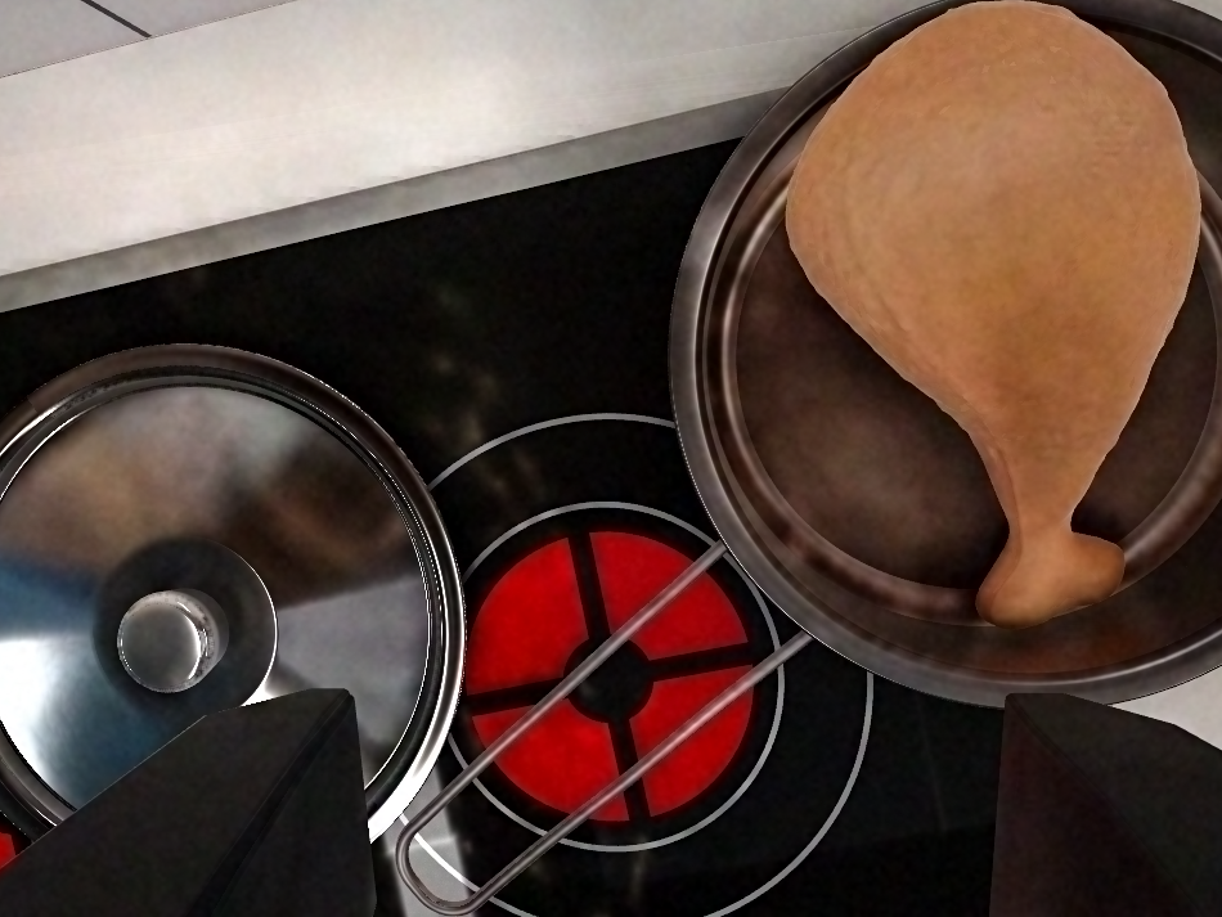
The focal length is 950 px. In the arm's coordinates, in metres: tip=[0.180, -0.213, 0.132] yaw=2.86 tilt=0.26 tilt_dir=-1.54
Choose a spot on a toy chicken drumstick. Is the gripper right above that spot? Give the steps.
Toy chicken drumstick: pixel (988, 248)
Spot straight below the gripper: (683, 573)
Error right in the image ≈ 0.035 m
Error up in the image ≈ 0.050 m
Image right, in the arm's axes = (cos(yaw), sin(yaw)) = (cos(2.86), sin(2.86)) = (-0.961, 0.278)
Image up, in the arm's axes = (-sin(yaw), cos(yaw)) = (-0.278, -0.961)
Move = error right · image right + error up · image up = 0.035 · (-0.961, 0.278) + 0.050 · (-0.278, -0.961) = (-0.048, -0.038) m
Target = tip + move = (0.180, -0.213) + (-0.048, -0.038) = (0.132, -0.251) m
Distance to move = √((-0.048)² + (-0.038)²) = 0.061 m
Lined up (within 0.02 m)? 0.061 ≥ 0.02, so no
